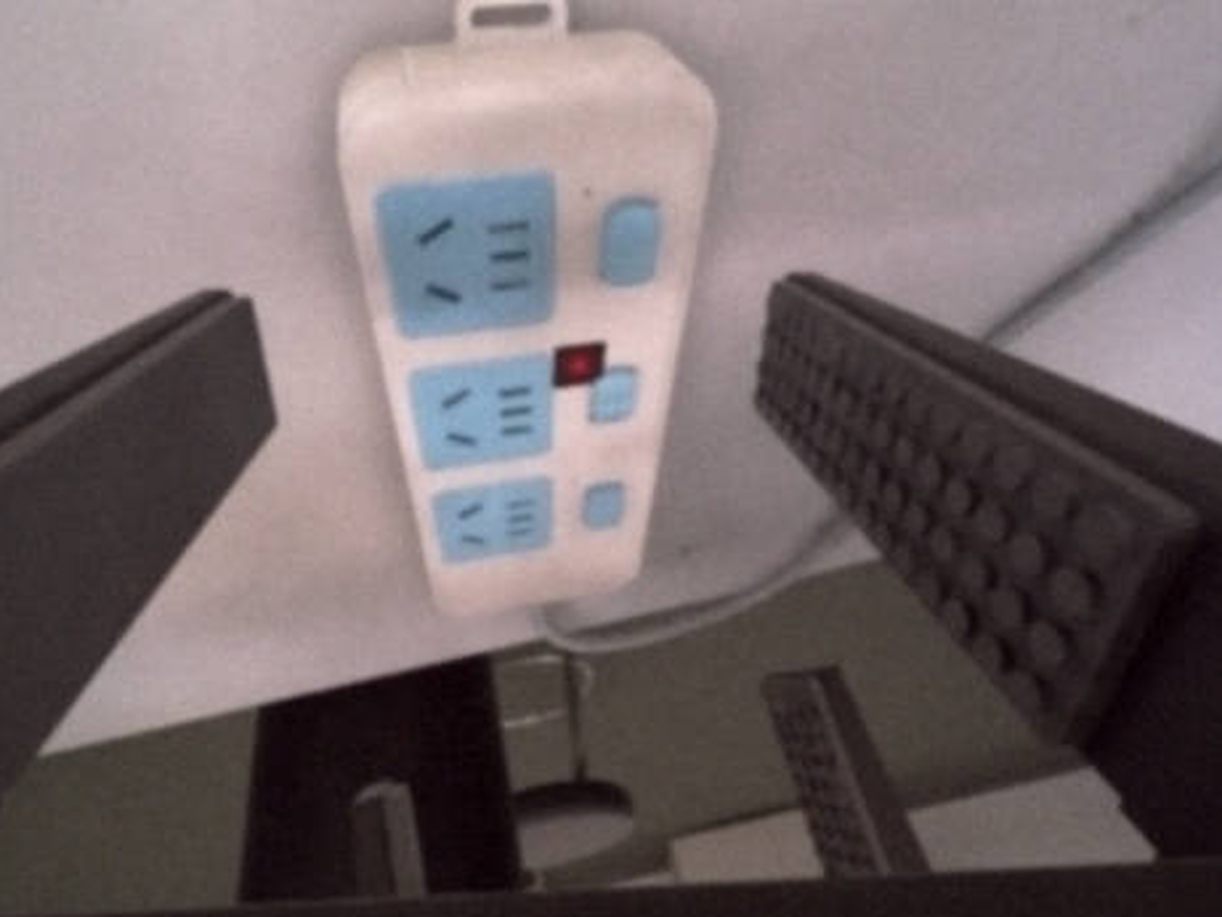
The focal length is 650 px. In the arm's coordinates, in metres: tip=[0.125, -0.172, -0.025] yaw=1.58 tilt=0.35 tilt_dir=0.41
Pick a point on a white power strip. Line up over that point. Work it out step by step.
White power strip: pixel (519, 306)
Going straight down, the gripper lands at: (488, 246)
Offset right in the image ≈ 0.006 m
Offset up in the image ≈ -0.014 m
Image right, in the arm's axes = (cos(yaw), sin(yaw)) = (cos(1.58), sin(1.58)) = (-0.009, 1.000)
Image up, in the arm's axes = (-sin(yaw), cos(yaw)) = (-1.000, -0.009)
Move = offset right × image right + offset up × image up = 0.006 × (-0.009, 1.000) + (-0.014) × (-1.000, -0.009) = (0.014, 0.006) m
Goal = tip + move = (0.125, -0.172) + (0.014, 0.006) = (0.139, -0.166) m
Distance to move = √(0.014² + 0.006²) = 0.015 m
Lined up to begin with (within 0.02 m)? 0.015 < 0.02, so yes
